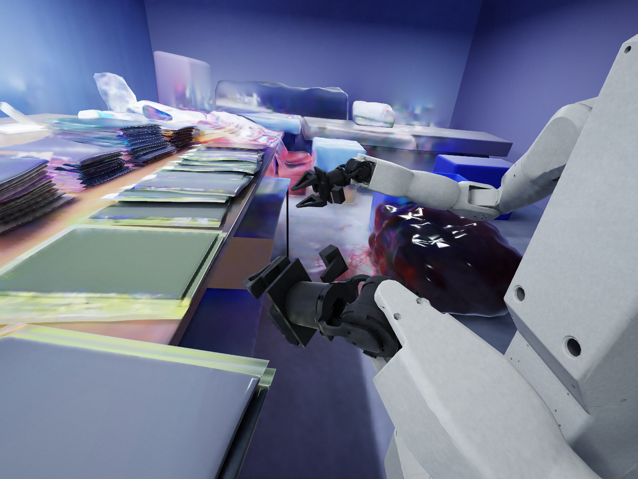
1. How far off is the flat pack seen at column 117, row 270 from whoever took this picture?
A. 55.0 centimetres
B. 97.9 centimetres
A
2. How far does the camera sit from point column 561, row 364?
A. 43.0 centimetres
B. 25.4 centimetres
A
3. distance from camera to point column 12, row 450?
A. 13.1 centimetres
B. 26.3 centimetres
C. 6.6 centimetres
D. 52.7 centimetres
B
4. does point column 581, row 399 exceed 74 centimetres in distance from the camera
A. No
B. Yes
A
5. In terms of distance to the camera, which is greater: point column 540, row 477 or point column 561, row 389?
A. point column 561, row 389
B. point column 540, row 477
A
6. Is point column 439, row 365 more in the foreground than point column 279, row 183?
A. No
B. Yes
B
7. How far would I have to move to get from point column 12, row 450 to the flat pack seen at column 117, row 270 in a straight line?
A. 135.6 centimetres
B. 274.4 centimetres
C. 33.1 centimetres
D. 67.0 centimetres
C
